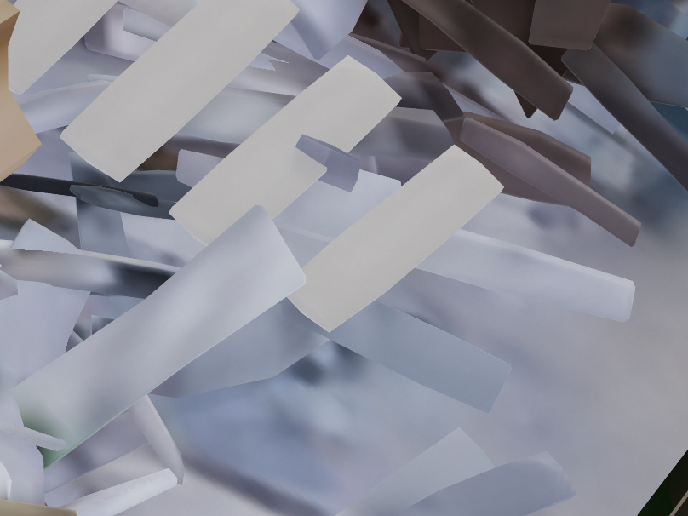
Using depth, how far is the off-white flat strip near [53, 25] from point [483, 17]? Answer in a sentence. Going straight from the off-white flat strip near [53, 25] to point [483, 17] covers 125 mm.
Distance between point [10, 503] and point [270, 153] please
Answer in a sentence. Measured point to point, point [10, 503] and point [270, 153] are 137 mm apart.
i need the depth for the off-white flat strip near [53, 25]
Answer in a sentence. Along the camera's viewing axis, the off-white flat strip near [53, 25] is 715 mm out.
Could you estimate how far point [483, 17] is from the camera? Answer in a sentence. Point [483, 17] sits 793 mm from the camera.
which of point [576, 163] and point [10, 503] does the camera see from farther away
Answer in a sentence. Looking at point [576, 163] and point [10, 503], the one further back is point [576, 163].
Could you tell me how far apart point [585, 60] and point [441, 475] really are? Answer in a sentence. Point [585, 60] and point [441, 475] are 143 mm apart.
what is distance of point [441, 475] to the camera
Answer in a sentence. Measured from the camera, point [441, 475] is 701 mm away.
